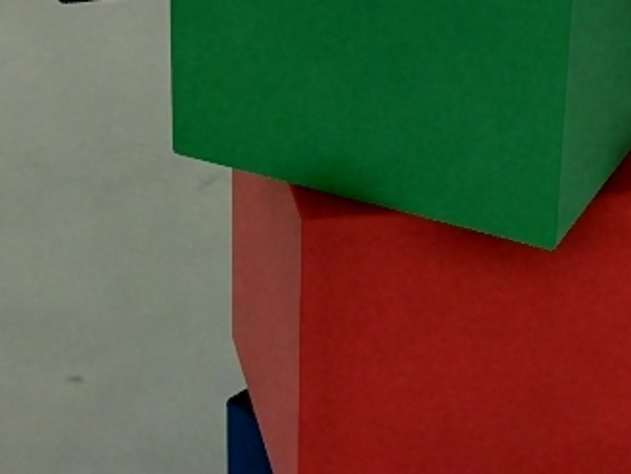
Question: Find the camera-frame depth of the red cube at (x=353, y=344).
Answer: 35.8 centimetres.

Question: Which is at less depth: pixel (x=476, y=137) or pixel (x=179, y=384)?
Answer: Pixel (x=476, y=137).

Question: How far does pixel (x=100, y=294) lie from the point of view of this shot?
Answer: 51.4 centimetres.

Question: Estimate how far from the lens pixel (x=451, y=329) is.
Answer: 35.9 centimetres.

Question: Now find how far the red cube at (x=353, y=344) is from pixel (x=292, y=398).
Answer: 1.3 centimetres.

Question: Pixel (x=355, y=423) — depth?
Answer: 36.4 centimetres.

